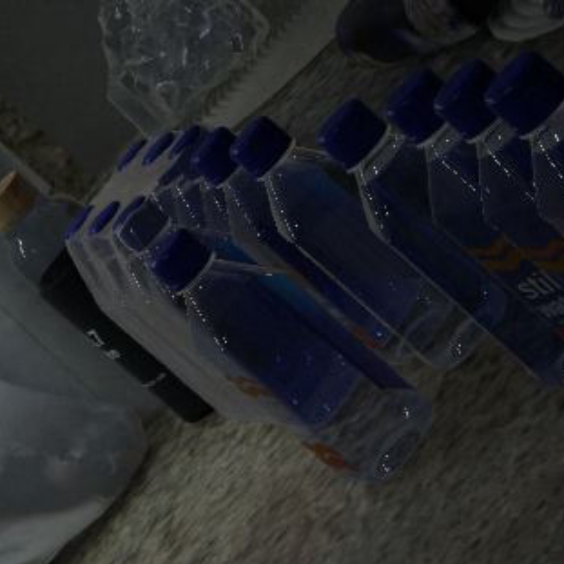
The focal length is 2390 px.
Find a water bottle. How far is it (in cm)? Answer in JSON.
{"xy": [327, 370], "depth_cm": 133.0}
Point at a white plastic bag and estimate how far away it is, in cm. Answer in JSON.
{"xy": [24, 468], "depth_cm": 176.4}
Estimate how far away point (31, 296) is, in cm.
183.7
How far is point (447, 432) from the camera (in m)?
1.33
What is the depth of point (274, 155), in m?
1.36
